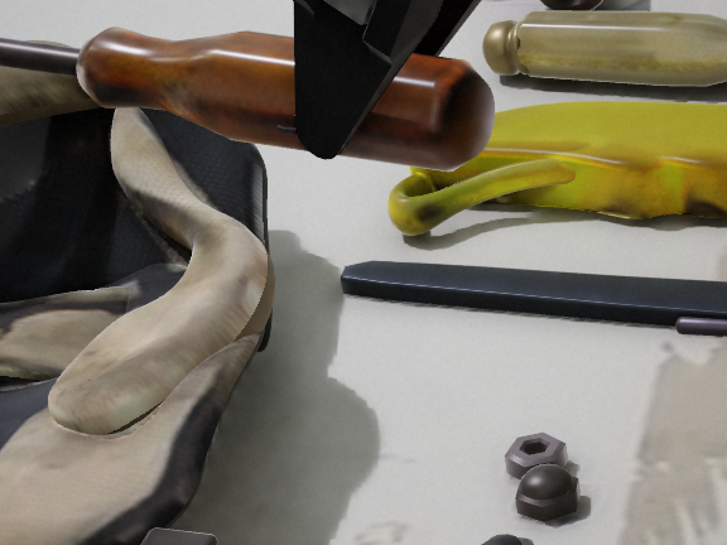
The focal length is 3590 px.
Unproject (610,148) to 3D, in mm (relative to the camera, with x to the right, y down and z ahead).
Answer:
(52, -26, 751)

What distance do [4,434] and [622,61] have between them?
19.9 centimetres

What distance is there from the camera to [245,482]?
2.249ft

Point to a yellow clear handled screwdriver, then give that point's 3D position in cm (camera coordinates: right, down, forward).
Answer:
(606,47), at (5.4, -5.0, 80.0)

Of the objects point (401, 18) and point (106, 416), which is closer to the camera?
point (401, 18)

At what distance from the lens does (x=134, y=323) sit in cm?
67.7

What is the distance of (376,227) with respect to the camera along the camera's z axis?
76.7 centimetres

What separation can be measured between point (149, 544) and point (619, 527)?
0.103 meters

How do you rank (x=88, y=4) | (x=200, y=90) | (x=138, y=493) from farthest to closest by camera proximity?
(x=88, y=4) → (x=138, y=493) → (x=200, y=90)

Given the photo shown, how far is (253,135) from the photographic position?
0.558 meters

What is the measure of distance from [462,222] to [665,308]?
0.068 m

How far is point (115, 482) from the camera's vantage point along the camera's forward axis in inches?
25.23

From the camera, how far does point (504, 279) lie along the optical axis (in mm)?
730

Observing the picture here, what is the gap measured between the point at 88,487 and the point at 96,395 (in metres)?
0.019

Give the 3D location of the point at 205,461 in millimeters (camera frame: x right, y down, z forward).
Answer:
(-28, 34, 647)

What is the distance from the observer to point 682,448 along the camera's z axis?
0.673 m

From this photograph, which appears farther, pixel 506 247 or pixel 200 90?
pixel 506 247

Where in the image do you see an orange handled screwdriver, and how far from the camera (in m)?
(239,72), 0.554 m

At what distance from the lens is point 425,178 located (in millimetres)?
768

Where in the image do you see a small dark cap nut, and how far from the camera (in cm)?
(550,481), 65.7 cm
